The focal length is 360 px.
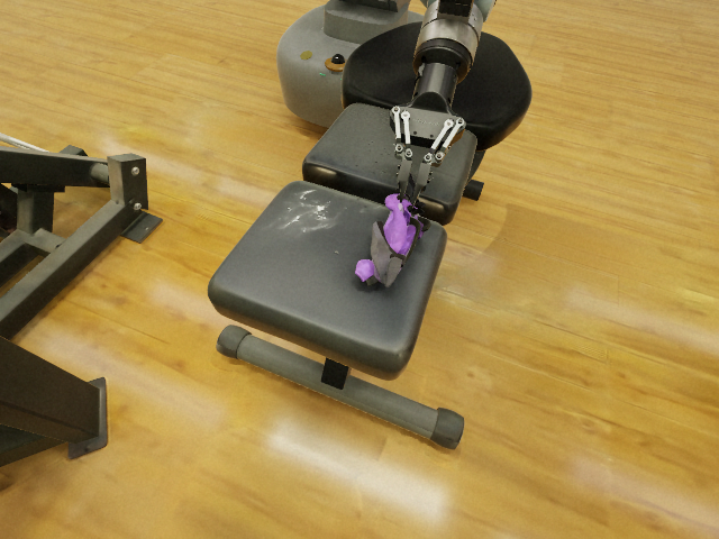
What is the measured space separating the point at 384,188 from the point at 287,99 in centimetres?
89.7

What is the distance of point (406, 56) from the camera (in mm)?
732

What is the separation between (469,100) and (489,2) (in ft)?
0.734

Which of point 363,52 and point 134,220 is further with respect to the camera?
point 134,220

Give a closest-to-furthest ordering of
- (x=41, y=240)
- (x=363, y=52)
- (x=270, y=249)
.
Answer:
(x=270, y=249)
(x=363, y=52)
(x=41, y=240)

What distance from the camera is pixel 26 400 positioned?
0.551 meters

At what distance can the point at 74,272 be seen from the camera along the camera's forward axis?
88.8 centimetres

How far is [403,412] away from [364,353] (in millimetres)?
409

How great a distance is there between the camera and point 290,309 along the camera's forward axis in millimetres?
376

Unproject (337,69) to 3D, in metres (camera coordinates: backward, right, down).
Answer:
(-1.041, -0.063, -0.580)

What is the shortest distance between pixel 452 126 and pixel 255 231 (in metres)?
0.265

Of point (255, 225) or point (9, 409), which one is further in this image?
point (9, 409)

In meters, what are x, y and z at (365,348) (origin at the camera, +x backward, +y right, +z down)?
(-0.357, 0.006, 0.079)

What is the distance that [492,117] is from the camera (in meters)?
0.635

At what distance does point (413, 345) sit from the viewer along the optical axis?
370 mm

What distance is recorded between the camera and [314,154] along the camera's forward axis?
20.93 inches

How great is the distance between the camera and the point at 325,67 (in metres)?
1.060

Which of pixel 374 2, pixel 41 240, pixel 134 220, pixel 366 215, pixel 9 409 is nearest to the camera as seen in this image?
pixel 366 215

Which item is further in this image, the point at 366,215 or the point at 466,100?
the point at 466,100

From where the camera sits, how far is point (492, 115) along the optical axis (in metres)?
0.638

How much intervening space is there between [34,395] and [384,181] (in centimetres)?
64.2

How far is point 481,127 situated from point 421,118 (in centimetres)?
24.6

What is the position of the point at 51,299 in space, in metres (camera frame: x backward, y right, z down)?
(-0.856, -0.733, 0.071)
